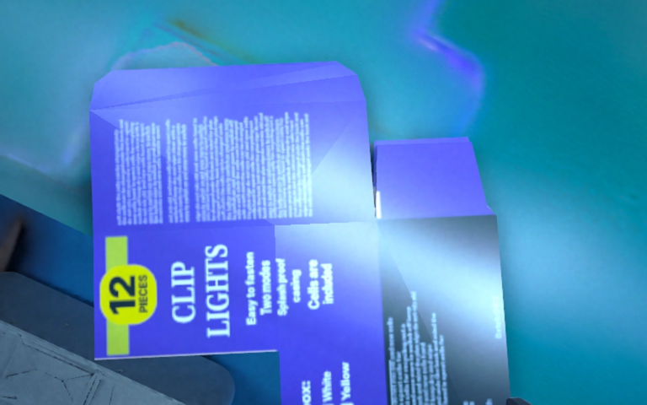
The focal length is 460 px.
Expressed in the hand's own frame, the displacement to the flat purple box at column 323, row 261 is 0.1 in to the right, 0.6 in up and 2.2 in forward.
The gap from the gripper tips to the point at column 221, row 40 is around 5.1 in.
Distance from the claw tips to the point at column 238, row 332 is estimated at 2.1 in.
